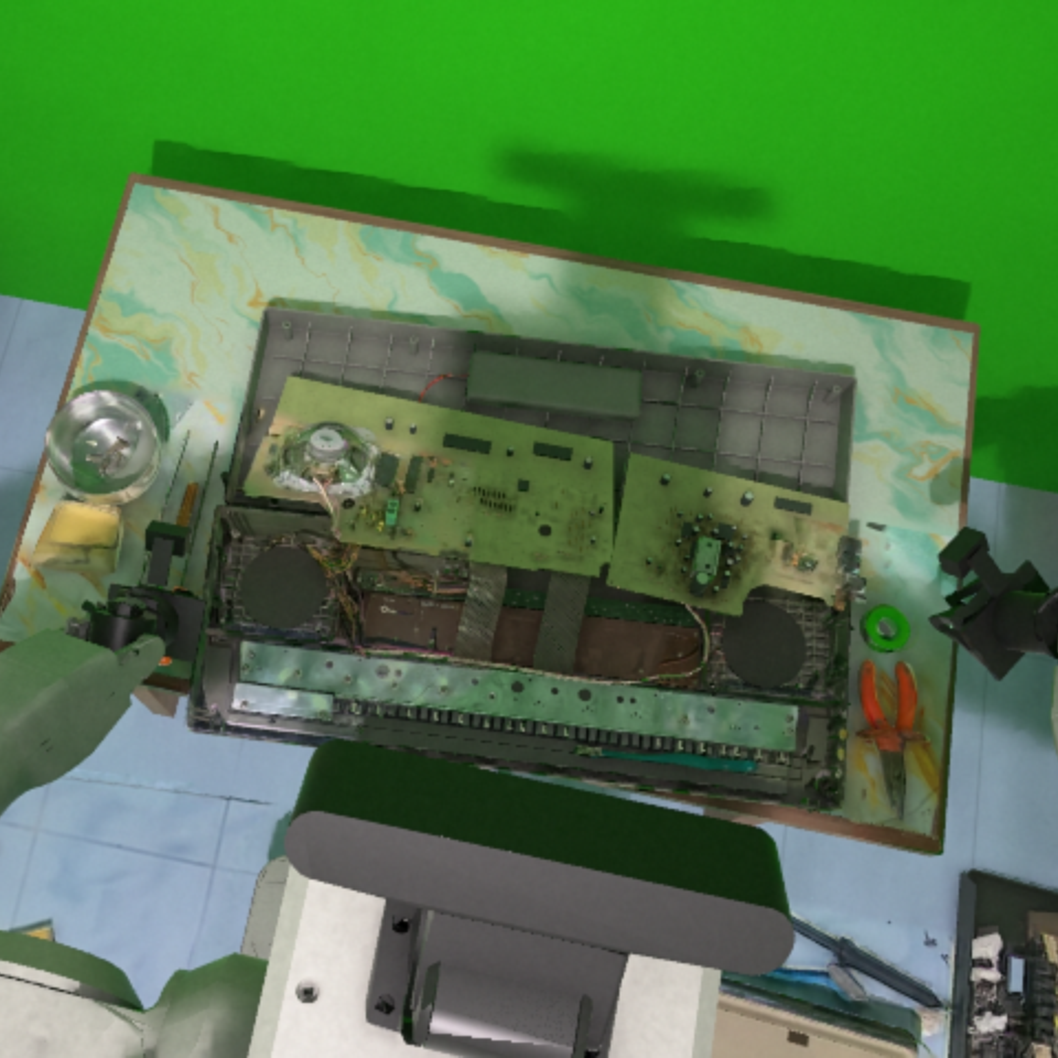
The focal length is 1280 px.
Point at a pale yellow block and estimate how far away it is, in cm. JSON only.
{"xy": [89, 543], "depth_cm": 142.8}
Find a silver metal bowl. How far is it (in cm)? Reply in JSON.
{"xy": [69, 457], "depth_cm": 149.1}
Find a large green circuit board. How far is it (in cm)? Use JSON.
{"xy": [501, 472], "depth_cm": 142.3}
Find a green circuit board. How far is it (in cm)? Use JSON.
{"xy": [713, 536], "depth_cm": 138.7}
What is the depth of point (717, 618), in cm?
142.1
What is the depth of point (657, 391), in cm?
150.5
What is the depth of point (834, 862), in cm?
215.0
